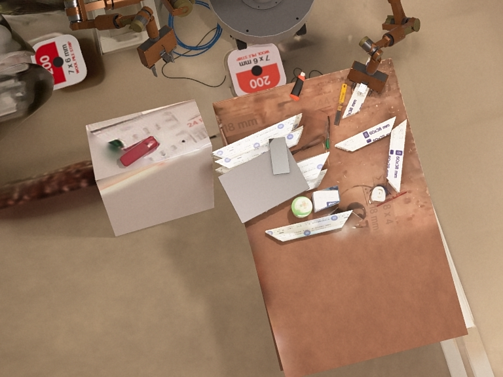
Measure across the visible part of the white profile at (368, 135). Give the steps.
Real size ≈ 23.8 cm
Opposite edges: (342, 148), (392, 125)
Size in pixels = sqrt((392 - 342)^2 + (148 - 125)^2) = 55 px
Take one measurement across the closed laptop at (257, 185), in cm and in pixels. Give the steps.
Real size ≈ 31.9 cm
Opposite edges: (230, 200), (297, 165)
Size in pixels = sqrt((297 - 230)^2 + (200 - 165)^2) = 76 px
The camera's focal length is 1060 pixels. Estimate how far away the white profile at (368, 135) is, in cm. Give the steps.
Distance from the camera = focal length * real size / size in pixels = 1060 * 23.8 / 55 = 458.7 cm
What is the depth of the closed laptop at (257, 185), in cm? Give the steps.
Distance from the camera = focal length * real size / size in pixels = 1060 * 31.9 / 76 = 444.9 cm
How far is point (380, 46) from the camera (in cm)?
429.4
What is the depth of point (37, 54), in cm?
533.2
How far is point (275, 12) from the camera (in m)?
5.07
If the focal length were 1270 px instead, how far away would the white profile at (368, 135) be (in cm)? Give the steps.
Distance from the camera = focal length * real size / size in pixels = 1270 * 23.8 / 55 = 549.6 cm
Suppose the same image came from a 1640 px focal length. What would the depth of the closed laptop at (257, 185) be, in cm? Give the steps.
Distance from the camera = focal length * real size / size in pixels = 1640 * 31.9 / 76 = 688.4 cm
